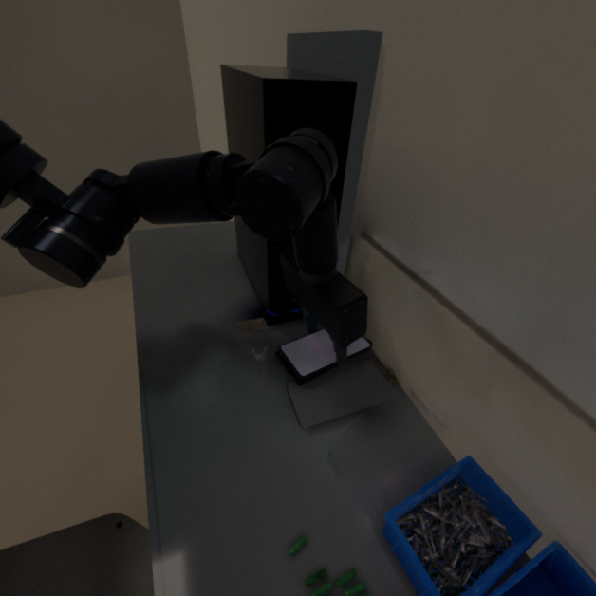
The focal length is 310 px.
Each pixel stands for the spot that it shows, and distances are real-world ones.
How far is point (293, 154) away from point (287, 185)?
0.141 ft

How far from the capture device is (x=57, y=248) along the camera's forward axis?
348 millimetres

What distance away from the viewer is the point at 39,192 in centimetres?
35.4

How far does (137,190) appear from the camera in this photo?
36.2 cm

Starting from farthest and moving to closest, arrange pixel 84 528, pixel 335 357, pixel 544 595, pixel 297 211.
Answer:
pixel 84 528 → pixel 335 357 → pixel 544 595 → pixel 297 211

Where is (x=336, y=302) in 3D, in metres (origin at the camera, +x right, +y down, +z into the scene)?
(0.048, 0.006, 0.388)

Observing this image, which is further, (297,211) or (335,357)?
(335,357)

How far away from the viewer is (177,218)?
368mm

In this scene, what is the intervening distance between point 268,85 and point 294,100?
3.8 centimetres

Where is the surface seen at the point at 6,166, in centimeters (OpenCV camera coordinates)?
(-29.5, -13.2, 33.0)

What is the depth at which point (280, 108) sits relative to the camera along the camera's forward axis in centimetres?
41.4

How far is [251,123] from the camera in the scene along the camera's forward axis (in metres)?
0.473

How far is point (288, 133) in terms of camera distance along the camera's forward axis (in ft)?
1.428

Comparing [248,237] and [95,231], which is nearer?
[95,231]

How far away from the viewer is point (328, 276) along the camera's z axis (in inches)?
16.25

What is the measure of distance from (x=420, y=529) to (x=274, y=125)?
0.531m

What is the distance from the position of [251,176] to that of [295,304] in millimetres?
382
